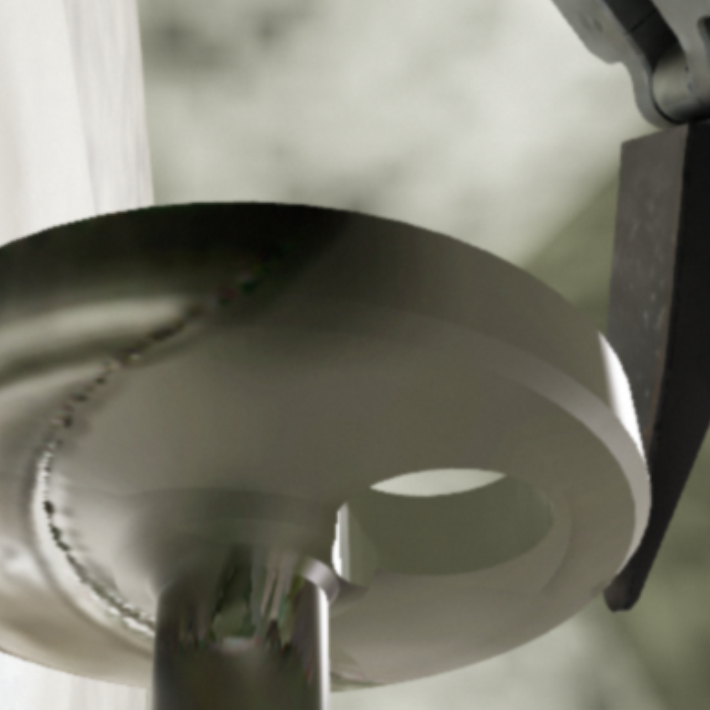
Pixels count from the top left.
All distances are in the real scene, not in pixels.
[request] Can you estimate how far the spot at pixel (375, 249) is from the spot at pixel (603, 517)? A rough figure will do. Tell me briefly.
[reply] Just about 5 cm.
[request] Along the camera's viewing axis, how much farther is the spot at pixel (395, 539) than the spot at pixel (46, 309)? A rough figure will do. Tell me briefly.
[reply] 4 cm behind.
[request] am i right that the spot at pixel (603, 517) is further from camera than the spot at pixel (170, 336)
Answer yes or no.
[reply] yes
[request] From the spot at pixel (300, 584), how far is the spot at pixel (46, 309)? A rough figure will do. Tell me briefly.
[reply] Roughly 5 cm.
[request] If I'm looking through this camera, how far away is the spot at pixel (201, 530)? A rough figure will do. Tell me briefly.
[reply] It's roughly 12 cm from the lens.
